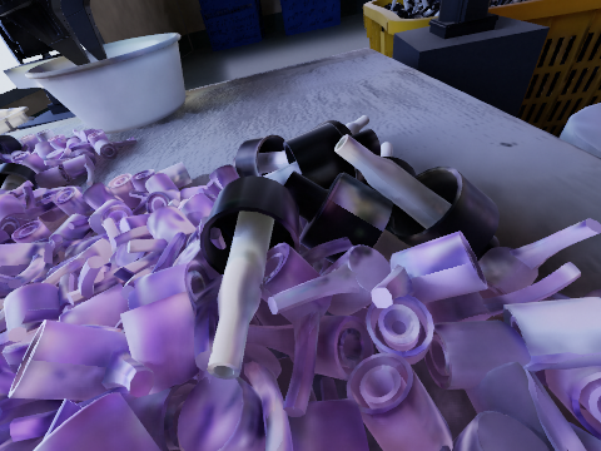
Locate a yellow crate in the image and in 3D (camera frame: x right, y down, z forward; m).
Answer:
(552, 16), at (0.449, -0.376, 0.552)

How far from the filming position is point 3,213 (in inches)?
5.99

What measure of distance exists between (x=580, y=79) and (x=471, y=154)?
2.328ft

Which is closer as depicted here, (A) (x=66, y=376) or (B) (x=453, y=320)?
(A) (x=66, y=376)

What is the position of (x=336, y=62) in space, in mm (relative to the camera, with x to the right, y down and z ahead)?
(45, -222, 389)

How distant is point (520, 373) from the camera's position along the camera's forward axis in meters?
0.07

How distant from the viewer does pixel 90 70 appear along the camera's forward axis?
10.02 inches

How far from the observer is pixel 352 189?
3.71 inches

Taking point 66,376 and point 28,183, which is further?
point 28,183

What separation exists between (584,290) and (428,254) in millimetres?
71

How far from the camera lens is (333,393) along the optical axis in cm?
8.1

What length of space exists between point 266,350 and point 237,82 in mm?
407

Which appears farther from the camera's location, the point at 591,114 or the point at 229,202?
the point at 591,114

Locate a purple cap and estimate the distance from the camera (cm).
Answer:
(371, 385), 6.8 cm

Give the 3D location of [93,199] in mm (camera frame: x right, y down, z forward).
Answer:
(-132, -16, 167)

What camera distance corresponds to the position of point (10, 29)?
13.83 inches

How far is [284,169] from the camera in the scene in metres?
0.12

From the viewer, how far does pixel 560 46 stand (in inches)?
23.56

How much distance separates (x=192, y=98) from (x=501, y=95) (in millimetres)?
416
